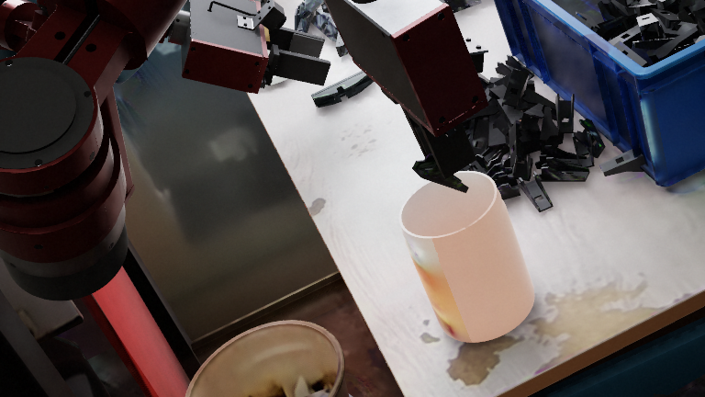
[INFO] depth of the pale orange cup at (460, 236): 878 mm
[INFO] depth of the single black clip at (427, 173): 876 mm
[INFO] depth of the spot at (83, 263): 679 mm
